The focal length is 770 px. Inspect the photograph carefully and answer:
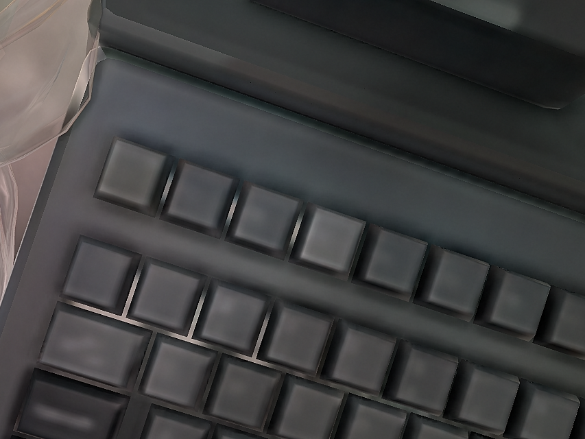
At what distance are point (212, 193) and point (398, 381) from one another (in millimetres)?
74

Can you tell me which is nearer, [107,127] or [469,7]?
[469,7]

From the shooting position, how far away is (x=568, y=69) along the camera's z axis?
194 mm

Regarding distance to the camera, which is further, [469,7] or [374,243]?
[374,243]

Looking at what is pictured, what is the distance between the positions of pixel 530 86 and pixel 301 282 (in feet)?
0.267

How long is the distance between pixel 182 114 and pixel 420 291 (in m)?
0.084

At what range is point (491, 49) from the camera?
0.638 feet

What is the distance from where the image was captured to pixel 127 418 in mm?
213

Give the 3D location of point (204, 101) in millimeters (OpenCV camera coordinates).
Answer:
(-24, -33, 216)

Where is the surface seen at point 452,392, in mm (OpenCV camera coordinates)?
(46, 50, 223)

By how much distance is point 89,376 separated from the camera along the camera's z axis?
20.6 cm

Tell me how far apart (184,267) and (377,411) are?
0.218 ft

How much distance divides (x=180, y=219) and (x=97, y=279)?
0.027 meters

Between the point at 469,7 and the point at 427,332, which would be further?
the point at 427,332

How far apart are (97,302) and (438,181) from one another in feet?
0.332

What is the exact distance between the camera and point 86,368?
0.205 metres

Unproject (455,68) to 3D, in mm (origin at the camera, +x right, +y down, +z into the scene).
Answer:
(44, -41, 208)

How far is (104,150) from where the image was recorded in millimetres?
212

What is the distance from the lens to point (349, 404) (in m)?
0.218

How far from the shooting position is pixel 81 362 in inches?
8.06

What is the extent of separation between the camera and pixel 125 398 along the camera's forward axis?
0.691 ft
